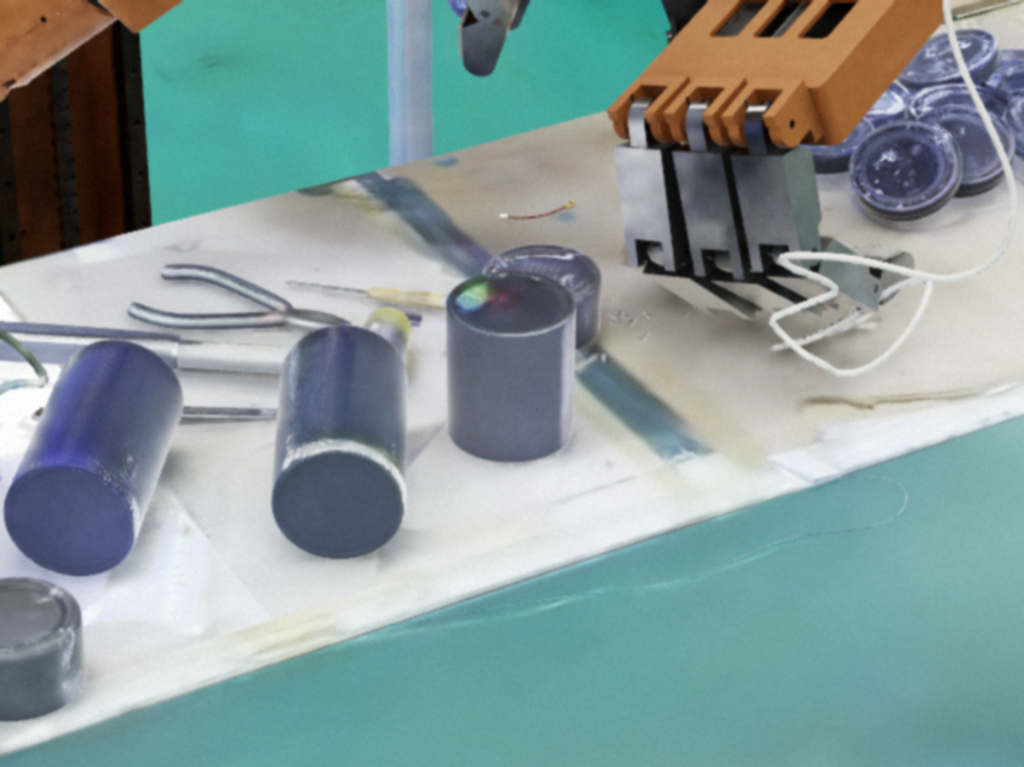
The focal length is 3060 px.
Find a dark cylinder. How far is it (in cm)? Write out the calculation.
Pixel: (342, 417)
Endpoints: (275, 441), (406, 442)
Size in pixels = √((406 - 275)² + (442 - 441)²) = 131 px
Actual size ≈ 6.3 cm
Depth = focal length × actual size / size in pixels = 3060 × 6.3 / 131 = 147.2 cm
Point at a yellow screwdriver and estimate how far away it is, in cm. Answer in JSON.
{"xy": [380, 295], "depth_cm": 167.1}
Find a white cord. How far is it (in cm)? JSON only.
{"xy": [849, 317], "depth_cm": 158.9}
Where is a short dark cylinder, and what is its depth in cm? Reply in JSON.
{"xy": [20, 677], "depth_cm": 134.7}
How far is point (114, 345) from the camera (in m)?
1.511
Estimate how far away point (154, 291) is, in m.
1.685
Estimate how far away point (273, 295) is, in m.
1.664
